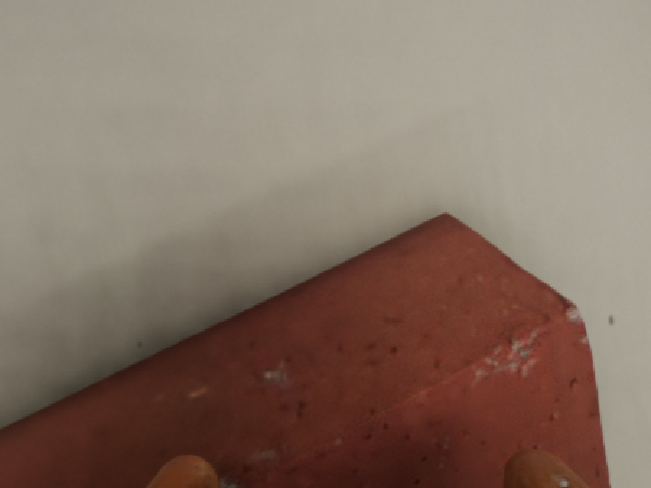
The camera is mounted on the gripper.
Q1. For this image, determine the depth of the spot at <31, 58>. A rough figure will do.
A1. About 0.16 m from the camera.

Q2. Of the spot at <130, 171> and the spot at <588, 199>, which one is farther from the camera?
A2. The spot at <588, 199> is further away.

Q3. Depth reading at the spot at <344, 58>? A rough figure will do.
A3. Close to 0.19 m.

Q4. Tell me if the spot at <72, 64> is beyond 0.09 m from the camera.
A4. yes

Q5. Measure the spot at <31, 58> to the spot at <588, 199>, straight line. A rough figure will do.
A5. Best guess: 0.14 m.

